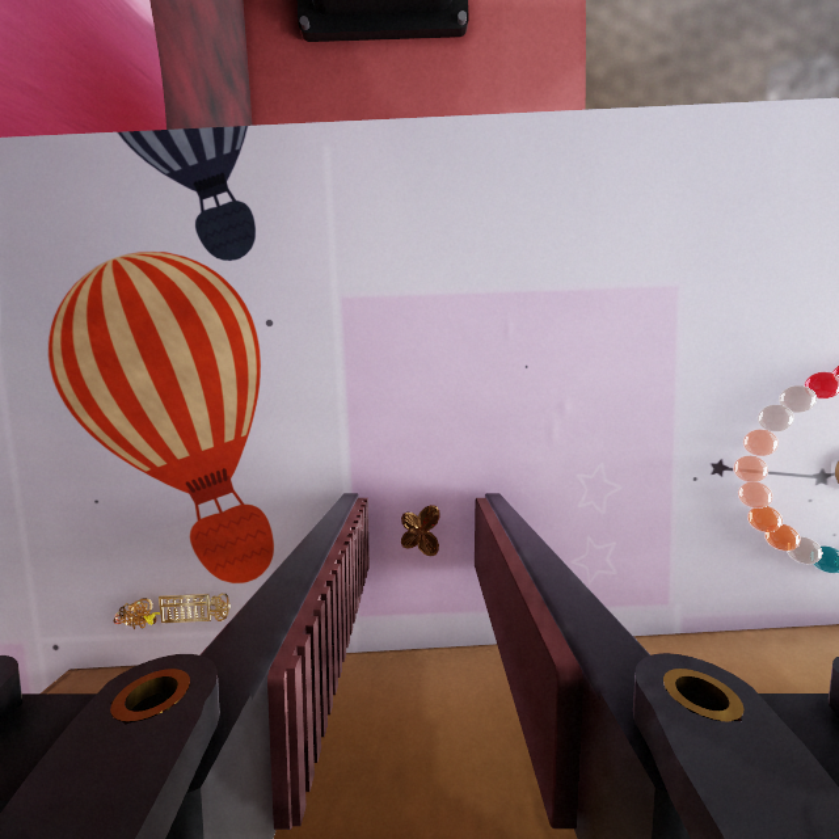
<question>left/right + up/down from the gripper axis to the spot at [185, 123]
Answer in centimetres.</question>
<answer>Move 19.4 centimetres left and 25.4 centimetres up.</answer>
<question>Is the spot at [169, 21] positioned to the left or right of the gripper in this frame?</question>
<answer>Left, no doubt.</answer>
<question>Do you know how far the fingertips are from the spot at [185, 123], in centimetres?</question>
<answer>About 40.0 centimetres straight-line.</answer>
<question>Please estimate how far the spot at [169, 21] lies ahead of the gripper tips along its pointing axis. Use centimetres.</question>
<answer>About 23.1 centimetres along the axis.</answer>
